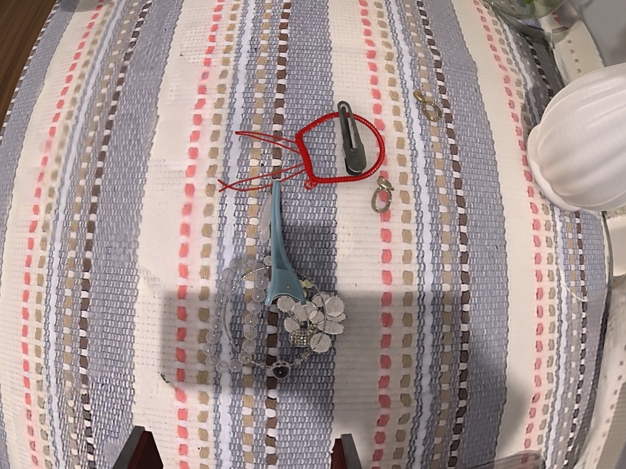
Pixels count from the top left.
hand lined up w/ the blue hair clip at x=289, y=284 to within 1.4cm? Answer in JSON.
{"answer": false}
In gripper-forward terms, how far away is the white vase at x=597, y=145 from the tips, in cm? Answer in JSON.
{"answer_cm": 6.9}
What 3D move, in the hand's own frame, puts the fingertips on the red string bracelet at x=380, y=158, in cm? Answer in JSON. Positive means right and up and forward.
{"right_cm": 8.0, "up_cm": 9.3, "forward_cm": 14.0}
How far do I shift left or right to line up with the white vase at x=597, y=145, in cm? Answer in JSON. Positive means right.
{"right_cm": 20.7}
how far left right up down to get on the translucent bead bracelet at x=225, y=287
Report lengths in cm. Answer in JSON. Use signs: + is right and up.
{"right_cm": -1.7, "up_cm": 2.1}
